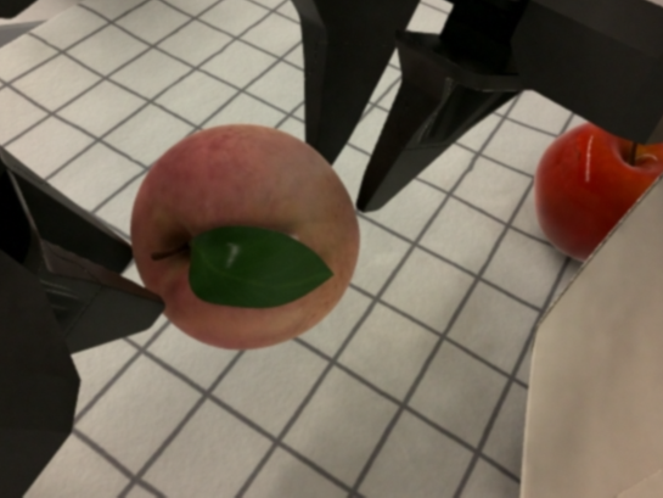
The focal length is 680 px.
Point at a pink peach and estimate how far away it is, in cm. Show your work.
Location: (275, 207)
Edge pixels: (180, 140), (307, 330)
Size in the image = √((307 - 180)² + (330 - 140)²) = 229 px
True size ≈ 7.2 cm
Depth = focal length · true size / size in the image = 680 · 7.2 / 229 = 21.4 cm
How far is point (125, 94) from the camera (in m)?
0.453
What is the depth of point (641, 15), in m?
0.150
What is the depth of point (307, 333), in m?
0.344
